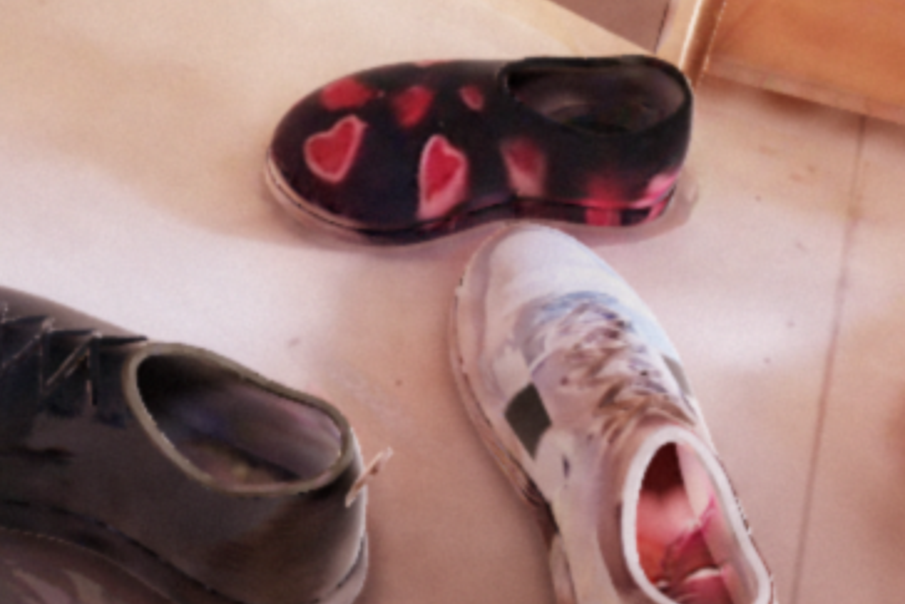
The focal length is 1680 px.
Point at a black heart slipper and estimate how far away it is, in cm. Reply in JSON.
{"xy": [336, 137], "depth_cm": 78.9}
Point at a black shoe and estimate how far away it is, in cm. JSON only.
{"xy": [155, 493], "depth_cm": 63.8}
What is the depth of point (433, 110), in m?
0.794
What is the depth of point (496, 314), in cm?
74.6
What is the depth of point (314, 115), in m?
0.798
